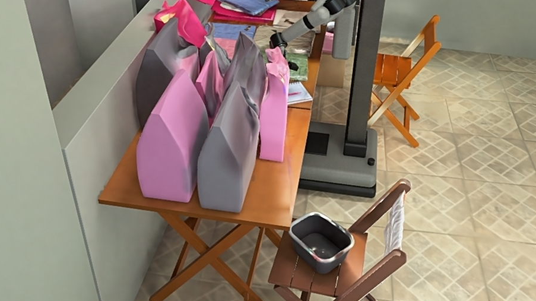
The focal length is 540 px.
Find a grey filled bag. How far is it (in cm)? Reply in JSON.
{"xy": [215, 173], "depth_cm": 182.7}
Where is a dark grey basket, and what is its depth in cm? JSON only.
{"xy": [320, 252], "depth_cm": 213.8}
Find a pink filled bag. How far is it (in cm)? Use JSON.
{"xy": [167, 175], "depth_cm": 188.6}
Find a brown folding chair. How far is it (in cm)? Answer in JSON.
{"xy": [301, 279], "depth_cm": 204.6}
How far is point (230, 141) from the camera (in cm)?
176.3
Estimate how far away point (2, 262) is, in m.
1.437
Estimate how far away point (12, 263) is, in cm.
148.3
